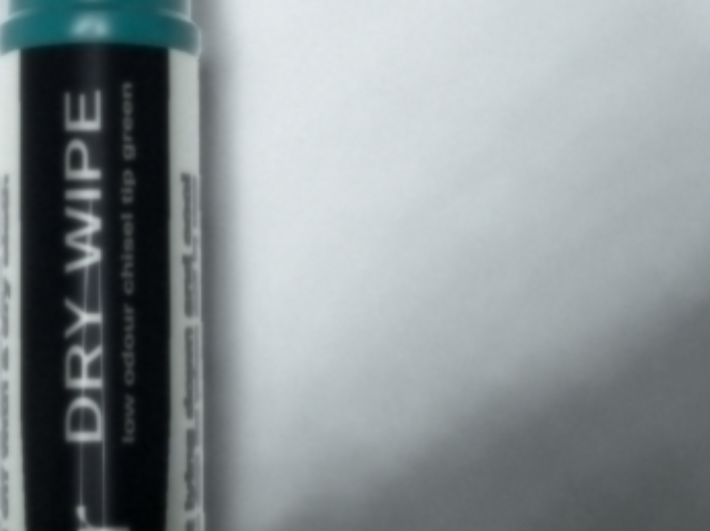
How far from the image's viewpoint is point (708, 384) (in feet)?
0.45

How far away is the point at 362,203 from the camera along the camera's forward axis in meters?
0.14

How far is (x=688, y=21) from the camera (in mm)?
138

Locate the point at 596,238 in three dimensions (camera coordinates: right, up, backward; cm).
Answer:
(2.0, 0.2, -13.7)

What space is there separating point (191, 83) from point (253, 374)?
0.03m

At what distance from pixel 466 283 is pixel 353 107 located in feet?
0.06

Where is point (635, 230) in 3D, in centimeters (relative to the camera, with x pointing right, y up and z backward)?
(2.3, 0.3, -13.7)

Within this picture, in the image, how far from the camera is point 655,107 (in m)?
0.14

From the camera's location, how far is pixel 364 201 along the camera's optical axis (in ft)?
0.44

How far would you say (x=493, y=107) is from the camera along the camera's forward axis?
0.448 feet

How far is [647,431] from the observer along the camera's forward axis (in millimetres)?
137

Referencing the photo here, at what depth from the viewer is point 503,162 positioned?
0.14 meters
